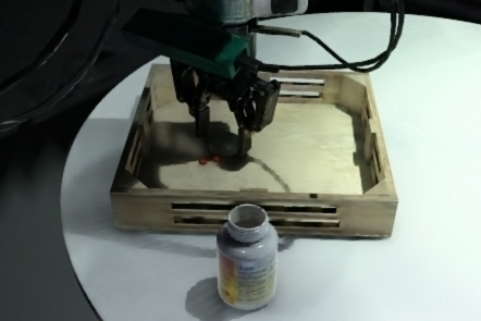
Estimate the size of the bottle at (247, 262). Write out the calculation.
Actual size ≈ 10.1 cm
Edges: (247, 204), (247, 309)
Size in the image = 309 - 204 = 105 px
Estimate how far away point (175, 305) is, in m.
0.60
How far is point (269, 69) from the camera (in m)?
0.60
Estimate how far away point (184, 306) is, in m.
0.60
